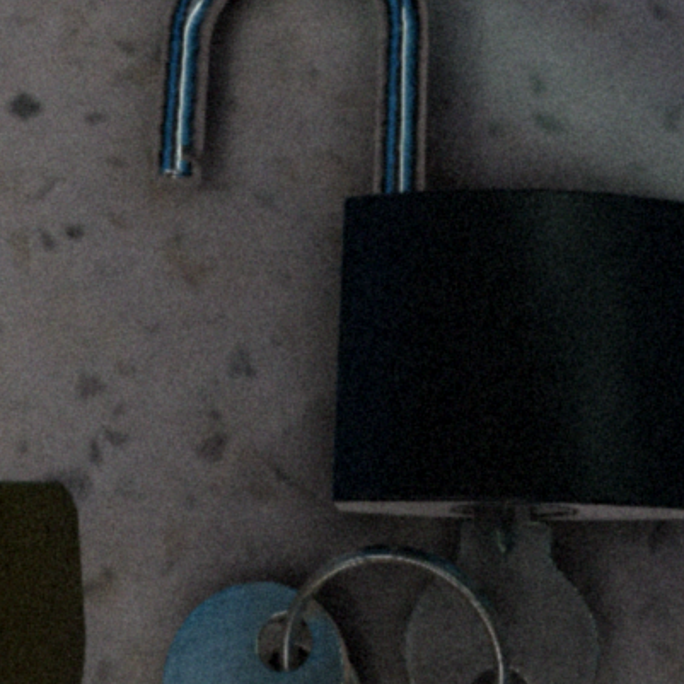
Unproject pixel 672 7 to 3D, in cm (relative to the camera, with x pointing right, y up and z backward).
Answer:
(3.4, 3.4, -13.8)

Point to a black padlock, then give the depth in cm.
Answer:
(536, 357), 11.6 cm

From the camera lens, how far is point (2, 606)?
7.6 cm

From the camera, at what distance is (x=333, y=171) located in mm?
136

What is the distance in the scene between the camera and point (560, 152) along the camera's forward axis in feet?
0.443

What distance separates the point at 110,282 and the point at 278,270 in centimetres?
1.6

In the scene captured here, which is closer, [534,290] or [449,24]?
[534,290]

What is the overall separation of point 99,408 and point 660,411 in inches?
2.07

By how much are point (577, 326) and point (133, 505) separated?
4.5cm

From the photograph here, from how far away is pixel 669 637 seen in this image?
0.405ft

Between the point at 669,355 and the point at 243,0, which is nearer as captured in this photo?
the point at 669,355

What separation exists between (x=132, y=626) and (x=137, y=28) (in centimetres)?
6.0

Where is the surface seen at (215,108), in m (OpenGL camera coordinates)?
(-0.013, 0.023, -0.138)

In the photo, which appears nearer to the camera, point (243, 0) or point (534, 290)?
point (534, 290)

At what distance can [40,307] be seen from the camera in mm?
134

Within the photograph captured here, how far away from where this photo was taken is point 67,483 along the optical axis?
130 millimetres

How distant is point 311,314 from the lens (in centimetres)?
13.3

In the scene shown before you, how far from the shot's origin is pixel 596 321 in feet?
0.384
